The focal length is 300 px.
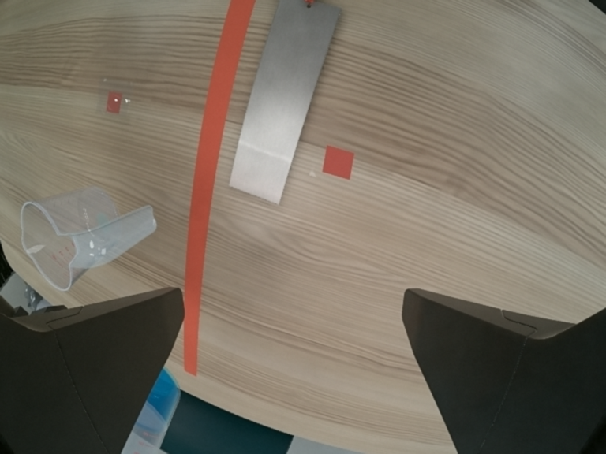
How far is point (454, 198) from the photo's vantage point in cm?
19.4

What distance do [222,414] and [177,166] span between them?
46.8 centimetres

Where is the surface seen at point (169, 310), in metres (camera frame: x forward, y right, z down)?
(0.077, -0.038, 0.024)

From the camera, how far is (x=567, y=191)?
167 millimetres

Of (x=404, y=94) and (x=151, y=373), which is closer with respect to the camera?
(x=151, y=373)

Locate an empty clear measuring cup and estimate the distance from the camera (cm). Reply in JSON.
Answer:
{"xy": [59, 249], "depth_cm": 25.0}

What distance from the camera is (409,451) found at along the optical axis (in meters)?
0.34

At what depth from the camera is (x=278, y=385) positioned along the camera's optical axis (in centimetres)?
31.9

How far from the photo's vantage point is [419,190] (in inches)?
7.82

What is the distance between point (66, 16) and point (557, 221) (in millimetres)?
521

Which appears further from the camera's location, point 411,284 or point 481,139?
point 411,284

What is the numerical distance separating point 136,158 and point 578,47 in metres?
0.38

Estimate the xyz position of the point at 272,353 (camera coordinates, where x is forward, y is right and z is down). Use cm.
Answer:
(29.6, -3.2, 13.5)

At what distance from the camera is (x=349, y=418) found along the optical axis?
32.1cm

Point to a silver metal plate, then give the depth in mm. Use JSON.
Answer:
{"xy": [305, 42], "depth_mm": 172}

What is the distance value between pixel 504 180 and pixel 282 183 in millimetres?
166

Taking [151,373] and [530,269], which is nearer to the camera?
[151,373]

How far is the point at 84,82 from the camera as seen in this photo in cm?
22.2

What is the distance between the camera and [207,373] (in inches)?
13.53
